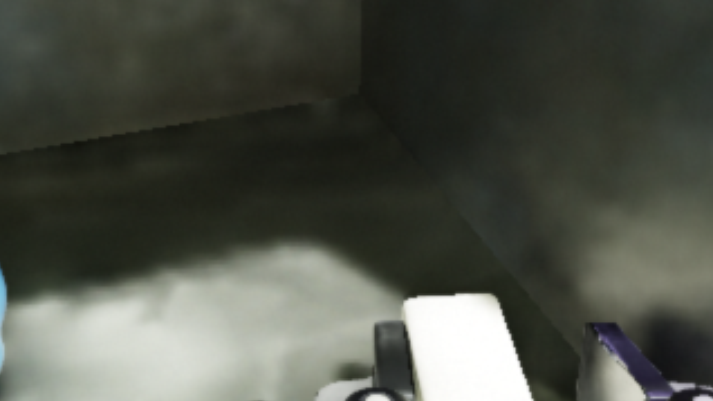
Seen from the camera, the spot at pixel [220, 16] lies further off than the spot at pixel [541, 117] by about 8 cm.
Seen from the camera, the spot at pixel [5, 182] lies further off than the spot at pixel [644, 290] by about 9 cm.
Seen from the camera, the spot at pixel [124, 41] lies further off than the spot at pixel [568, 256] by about 7 cm.
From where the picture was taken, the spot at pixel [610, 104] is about 16 cm away.
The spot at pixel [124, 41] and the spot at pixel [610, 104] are 17 cm apart.
